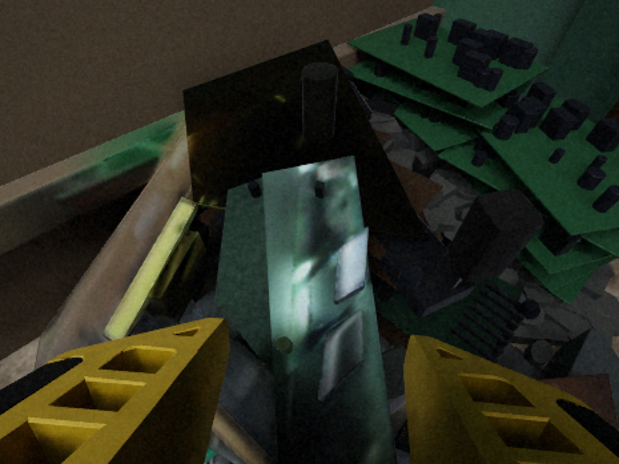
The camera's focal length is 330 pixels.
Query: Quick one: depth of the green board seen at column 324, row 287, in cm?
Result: 14.8cm.
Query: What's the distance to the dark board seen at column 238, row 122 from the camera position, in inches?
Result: About 8.4in.
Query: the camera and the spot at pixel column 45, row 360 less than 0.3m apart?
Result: Yes
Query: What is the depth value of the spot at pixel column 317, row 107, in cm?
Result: Looks like 18.3cm.
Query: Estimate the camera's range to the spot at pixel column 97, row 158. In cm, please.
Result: It's about 22.9cm away.
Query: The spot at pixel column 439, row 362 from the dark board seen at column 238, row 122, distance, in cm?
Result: That's roughly 18.9cm.
